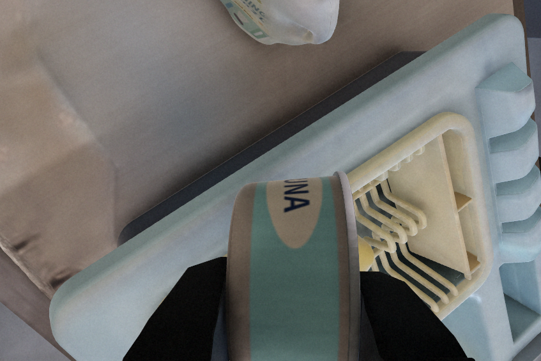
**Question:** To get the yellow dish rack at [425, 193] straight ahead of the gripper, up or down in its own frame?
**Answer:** Move down.

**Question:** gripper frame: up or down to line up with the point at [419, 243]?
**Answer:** Go down.

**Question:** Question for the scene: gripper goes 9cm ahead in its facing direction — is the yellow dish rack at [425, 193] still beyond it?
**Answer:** yes

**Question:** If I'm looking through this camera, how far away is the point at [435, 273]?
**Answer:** 26.5cm, roughly.

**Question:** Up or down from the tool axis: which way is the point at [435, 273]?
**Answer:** Go down.

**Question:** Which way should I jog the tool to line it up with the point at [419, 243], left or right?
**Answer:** Easy: right.

